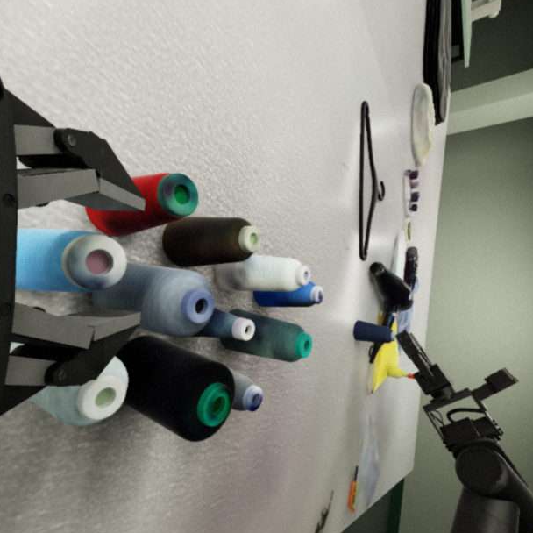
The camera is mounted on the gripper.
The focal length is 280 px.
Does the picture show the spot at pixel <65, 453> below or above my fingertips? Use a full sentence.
In the picture, the spot at pixel <65, 453> is below the fingertips.

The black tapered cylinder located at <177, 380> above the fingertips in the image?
No.

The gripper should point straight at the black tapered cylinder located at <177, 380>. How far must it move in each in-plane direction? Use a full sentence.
The gripper is lined up with the black tapered cylinder located at <177, 380> once it moves 0.010 m to the right and 0.085 m down.

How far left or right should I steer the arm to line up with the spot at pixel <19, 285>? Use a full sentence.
Measured sideways from the fingers, the position of the spot at pixel <19, 285> is 0.086 m to the left.

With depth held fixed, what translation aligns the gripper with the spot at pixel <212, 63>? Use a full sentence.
For the TCP to aim directly at the spot at pixel <212, 63>, the required in-plane correction is 0.001 m to the right and 0.239 m up.

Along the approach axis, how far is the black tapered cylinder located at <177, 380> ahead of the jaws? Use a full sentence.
The gripper's remaining advance to be level with the black tapered cylinder located at <177, 380> is 0.054 m.

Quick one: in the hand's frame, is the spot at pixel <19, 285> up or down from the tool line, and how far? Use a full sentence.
The TCP, moving up or down in the gripper frame to center on the spot at pixel <19, 285>, needs to go 0.015 m down.

